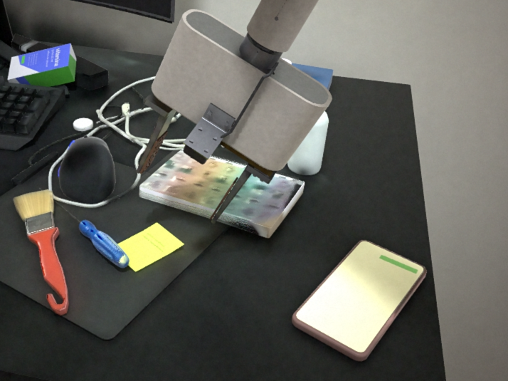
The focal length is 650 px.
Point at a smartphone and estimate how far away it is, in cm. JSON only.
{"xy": [339, 317], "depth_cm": 61.7}
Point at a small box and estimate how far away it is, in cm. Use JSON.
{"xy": [55, 58], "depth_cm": 100.5}
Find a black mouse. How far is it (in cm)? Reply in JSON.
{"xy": [77, 180], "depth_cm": 76.3}
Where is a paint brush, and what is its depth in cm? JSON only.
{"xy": [45, 232], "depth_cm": 70.7}
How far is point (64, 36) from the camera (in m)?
1.284
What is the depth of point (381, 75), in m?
1.153
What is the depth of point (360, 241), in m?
0.716
